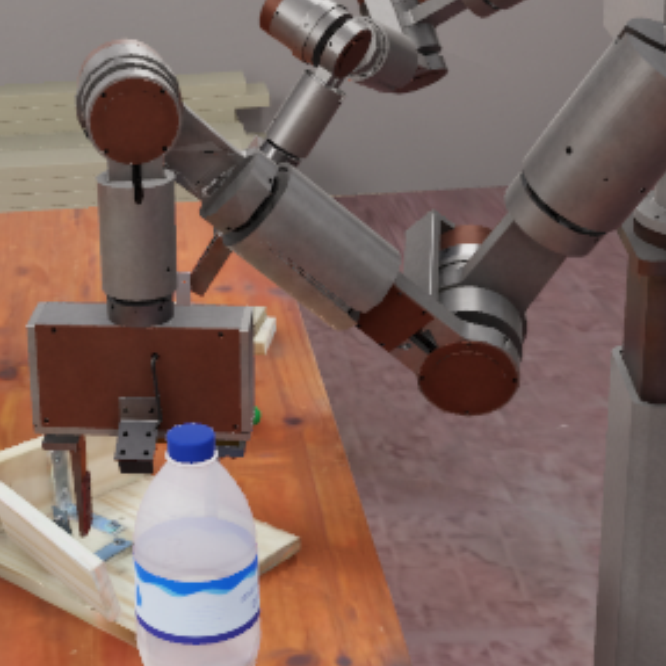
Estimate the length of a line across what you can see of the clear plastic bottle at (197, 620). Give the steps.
True size ≈ 7.9 cm
Edge pixels: (135, 624), (259, 618)
Size in pixels = √((259 - 135)² + (624 - 618)²) = 124 px
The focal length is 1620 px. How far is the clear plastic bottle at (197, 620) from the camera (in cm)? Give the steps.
Depth = focal length × true size / size in pixels = 1620 × 7.9 / 124 = 103.2 cm
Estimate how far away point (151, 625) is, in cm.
101.7
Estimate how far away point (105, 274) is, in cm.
108.5
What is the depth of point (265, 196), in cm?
109.5
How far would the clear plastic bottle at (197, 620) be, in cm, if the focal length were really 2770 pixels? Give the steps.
Depth = focal length × true size / size in pixels = 2770 × 7.9 / 124 = 176.5 cm
